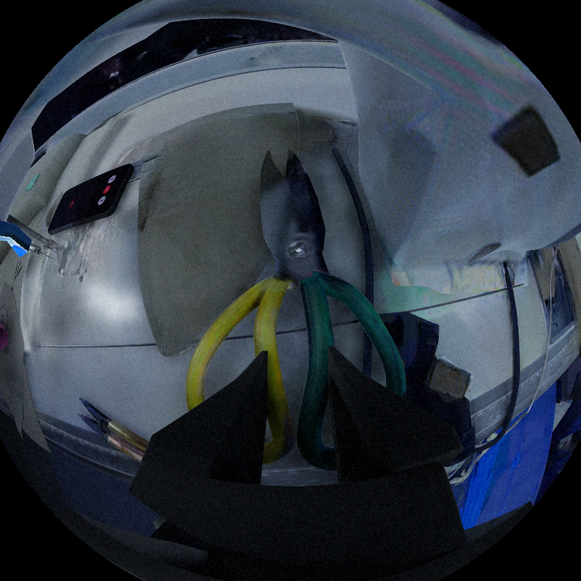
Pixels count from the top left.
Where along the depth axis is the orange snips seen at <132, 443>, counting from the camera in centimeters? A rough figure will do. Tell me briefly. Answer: The depth is 11 cm.
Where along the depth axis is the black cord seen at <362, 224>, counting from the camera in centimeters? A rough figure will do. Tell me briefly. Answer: The depth is 15 cm.
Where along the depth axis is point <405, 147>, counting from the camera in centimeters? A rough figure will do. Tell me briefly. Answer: The depth is 6 cm.
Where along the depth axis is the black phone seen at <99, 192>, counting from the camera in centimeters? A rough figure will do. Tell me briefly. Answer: The depth is 18 cm.
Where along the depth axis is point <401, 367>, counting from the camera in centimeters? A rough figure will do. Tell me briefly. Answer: The depth is 10 cm.
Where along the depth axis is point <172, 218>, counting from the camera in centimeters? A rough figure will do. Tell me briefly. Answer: The depth is 16 cm.
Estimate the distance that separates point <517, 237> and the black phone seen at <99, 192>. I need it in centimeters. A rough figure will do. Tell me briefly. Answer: About 40 cm apart.
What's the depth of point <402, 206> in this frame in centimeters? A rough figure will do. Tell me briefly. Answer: Maybe 10 cm.
